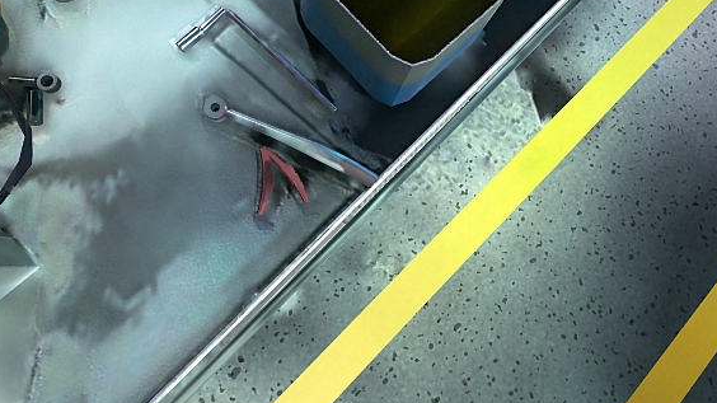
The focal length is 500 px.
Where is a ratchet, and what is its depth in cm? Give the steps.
Position in the image: (357, 168)
Edge pixels: (204, 104), (374, 182)
Span in pixels = √((374 - 204)² + (182 - 104)²) = 187 px
True span ≈ 19.8 cm
Depth = focal length × true span / span in pixels = 500 × 19.8 / 187 = 52.9 cm
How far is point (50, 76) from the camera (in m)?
0.53
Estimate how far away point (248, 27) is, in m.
0.57
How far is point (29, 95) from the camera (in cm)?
51.5
